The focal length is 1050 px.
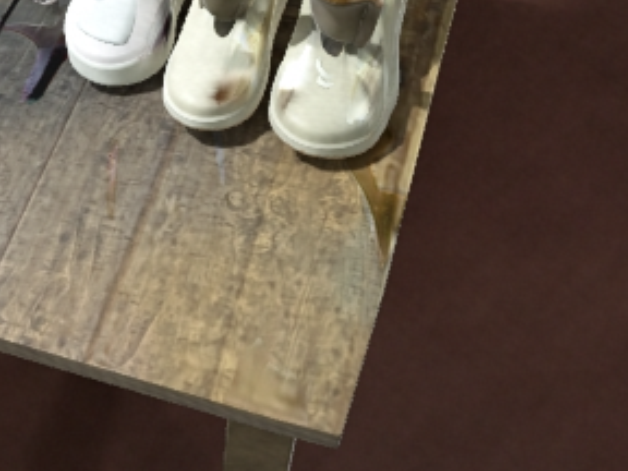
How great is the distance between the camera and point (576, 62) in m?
2.37

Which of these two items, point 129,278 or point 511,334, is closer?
point 129,278

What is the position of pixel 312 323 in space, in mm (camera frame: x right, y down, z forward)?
(-2, 71, 862)

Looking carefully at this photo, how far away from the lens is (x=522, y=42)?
2.40 meters

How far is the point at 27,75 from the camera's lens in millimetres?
995

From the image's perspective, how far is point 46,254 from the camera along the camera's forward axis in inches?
34.37

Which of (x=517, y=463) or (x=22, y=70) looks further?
(x=517, y=463)

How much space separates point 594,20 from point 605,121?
31.5 cm

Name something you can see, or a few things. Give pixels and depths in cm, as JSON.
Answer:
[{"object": "beige sneaker", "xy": [347, 22], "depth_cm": 91.0}]

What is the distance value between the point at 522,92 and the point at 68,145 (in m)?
1.52

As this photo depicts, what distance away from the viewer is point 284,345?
2.779ft

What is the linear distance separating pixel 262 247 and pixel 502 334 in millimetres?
1101

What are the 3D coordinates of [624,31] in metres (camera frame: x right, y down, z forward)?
(0.693, -0.462, 2.449)

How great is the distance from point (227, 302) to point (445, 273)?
3.833 ft

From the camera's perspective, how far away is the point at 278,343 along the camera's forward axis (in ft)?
2.78

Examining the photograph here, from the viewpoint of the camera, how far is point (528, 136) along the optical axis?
2223 millimetres

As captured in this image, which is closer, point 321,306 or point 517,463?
point 321,306

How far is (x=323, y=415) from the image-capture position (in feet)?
2.67
